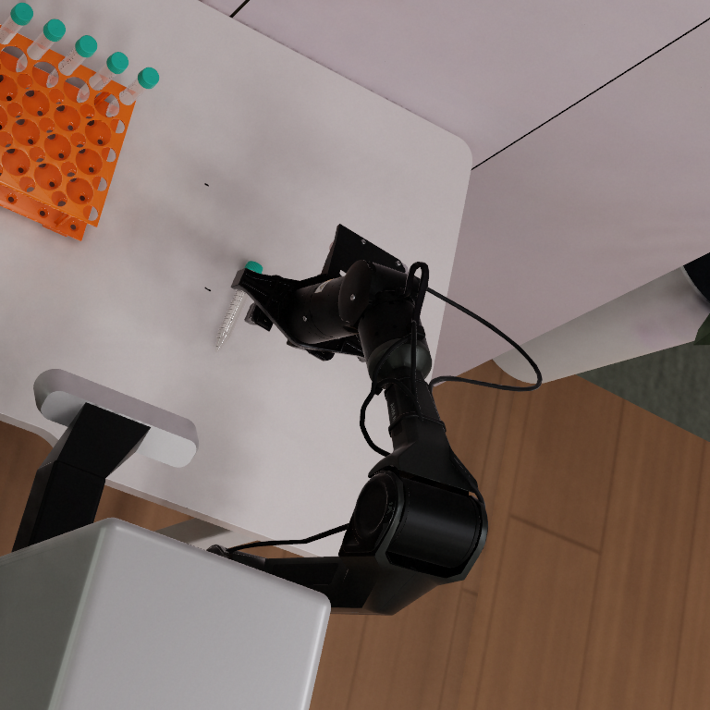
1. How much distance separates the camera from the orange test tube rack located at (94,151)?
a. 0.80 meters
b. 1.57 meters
b. 1.57 meters
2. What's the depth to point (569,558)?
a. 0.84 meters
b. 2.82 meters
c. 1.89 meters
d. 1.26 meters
b. 2.82 meters
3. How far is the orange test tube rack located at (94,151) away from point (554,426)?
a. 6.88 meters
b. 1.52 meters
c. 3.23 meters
b. 1.52 meters
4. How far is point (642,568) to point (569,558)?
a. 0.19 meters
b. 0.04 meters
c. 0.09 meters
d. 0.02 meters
a. 0.19 meters
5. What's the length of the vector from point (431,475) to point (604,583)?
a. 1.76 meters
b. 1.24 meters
a. 1.76 meters
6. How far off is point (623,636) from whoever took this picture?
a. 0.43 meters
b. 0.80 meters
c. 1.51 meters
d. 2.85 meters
d. 2.85 meters
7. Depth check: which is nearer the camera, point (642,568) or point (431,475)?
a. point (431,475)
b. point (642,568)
a. point (431,475)
